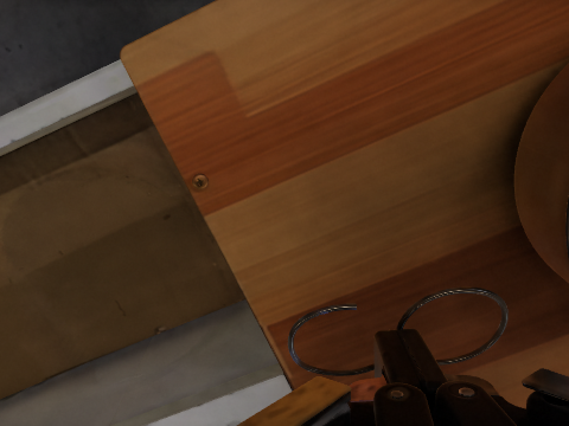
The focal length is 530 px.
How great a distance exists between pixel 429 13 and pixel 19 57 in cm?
73.3

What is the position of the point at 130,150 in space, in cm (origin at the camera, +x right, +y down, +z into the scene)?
(-9.1, -3.7, 31.7)

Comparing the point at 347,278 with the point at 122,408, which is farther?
the point at 122,408

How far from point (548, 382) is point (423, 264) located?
0.124 meters

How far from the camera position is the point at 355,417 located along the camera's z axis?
12.3 centimetres

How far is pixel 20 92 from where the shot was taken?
791 mm

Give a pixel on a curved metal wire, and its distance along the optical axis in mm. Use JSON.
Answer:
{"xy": [403, 320], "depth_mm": 161}

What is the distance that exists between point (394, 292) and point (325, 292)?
0.031 m

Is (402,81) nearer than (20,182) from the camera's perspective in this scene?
Yes

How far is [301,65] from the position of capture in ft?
0.701

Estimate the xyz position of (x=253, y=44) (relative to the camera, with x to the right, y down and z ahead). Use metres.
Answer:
(-0.012, -0.067, 0.212)

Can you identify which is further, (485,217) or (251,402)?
(251,402)

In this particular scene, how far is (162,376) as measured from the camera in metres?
0.319

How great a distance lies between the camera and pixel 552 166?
0.591 feet

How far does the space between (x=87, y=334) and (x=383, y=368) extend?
277mm

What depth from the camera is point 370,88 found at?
216mm

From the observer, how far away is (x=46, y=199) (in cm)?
33.2

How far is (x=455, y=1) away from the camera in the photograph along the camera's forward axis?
0.205m
